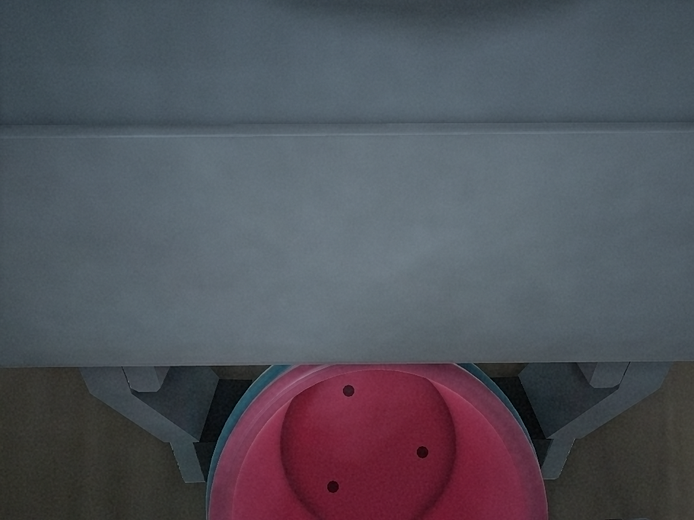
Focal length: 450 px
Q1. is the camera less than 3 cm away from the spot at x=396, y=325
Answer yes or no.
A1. No

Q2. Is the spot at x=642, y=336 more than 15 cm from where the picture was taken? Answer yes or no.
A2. No

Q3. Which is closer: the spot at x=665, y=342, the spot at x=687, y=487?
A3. spot at x=665, y=342

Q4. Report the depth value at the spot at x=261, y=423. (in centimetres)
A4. 8.1

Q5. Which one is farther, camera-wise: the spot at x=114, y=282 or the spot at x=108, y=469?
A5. spot at x=108, y=469

